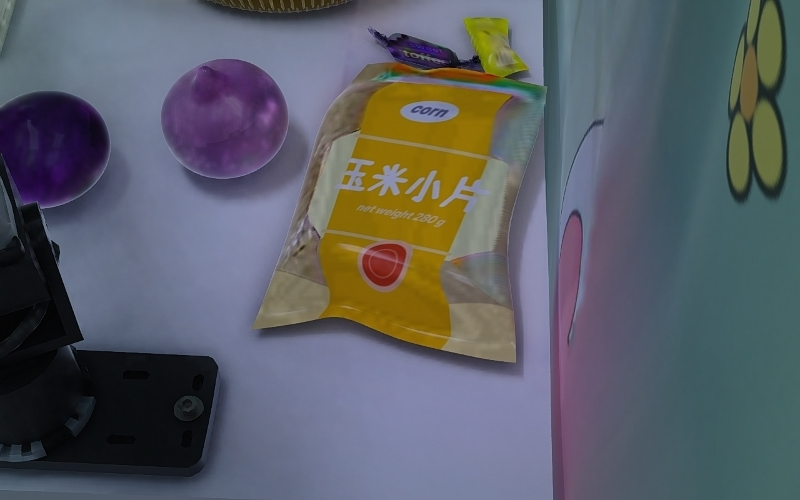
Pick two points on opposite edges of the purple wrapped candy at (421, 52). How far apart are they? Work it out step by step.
Physical size ≈ 7.7 cm
Edges: (377, 40), (483, 69)
Apparent size = √((483 - 377)² + (69 - 40)²) = 110 px
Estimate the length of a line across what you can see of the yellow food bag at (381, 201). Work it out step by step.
Physical size ≈ 12.7 cm
Edges: (300, 191), (511, 218)
Apparent size = √((511 - 300)² + (218 - 191)²) = 213 px
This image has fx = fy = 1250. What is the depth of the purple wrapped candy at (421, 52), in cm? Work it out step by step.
Distance = focal length · physical size / apparent size = 1250 · 7.7 / 110 = 87.5 cm
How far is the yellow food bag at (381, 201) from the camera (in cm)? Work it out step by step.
Distance = focal length · physical size / apparent size = 1250 · 12.7 / 213 = 74.5 cm
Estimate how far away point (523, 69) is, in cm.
83.7
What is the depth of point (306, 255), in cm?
71.3
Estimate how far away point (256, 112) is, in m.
0.751
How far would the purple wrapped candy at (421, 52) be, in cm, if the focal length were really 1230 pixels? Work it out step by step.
Distance = focal length · physical size / apparent size = 1230 · 7.7 / 110 = 86.1 cm
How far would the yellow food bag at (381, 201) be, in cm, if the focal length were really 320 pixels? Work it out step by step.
Distance = focal length · physical size / apparent size = 320 · 12.7 / 213 = 19.1 cm
